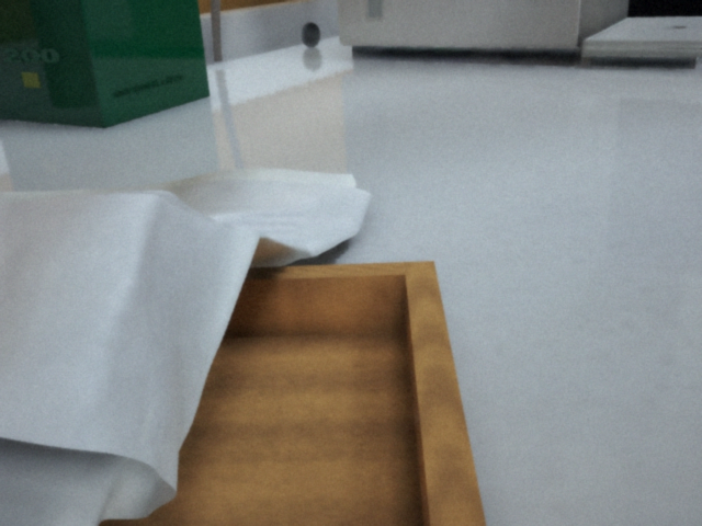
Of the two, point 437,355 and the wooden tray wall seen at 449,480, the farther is point 437,355.
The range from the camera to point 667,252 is 10in.
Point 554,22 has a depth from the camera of 24in.
